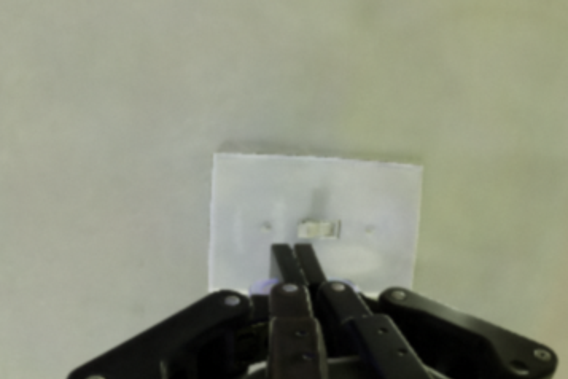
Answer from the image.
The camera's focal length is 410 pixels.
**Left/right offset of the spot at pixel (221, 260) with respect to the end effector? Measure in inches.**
left by 1.1

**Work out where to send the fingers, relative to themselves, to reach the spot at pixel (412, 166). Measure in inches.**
right by 3.3; up by 1.2; forward by 2.7

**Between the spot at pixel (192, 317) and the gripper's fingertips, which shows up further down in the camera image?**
the spot at pixel (192, 317)

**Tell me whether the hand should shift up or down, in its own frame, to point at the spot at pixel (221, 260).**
down

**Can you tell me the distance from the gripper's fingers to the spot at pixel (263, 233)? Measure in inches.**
2.6

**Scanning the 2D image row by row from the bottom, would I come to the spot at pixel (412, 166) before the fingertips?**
no

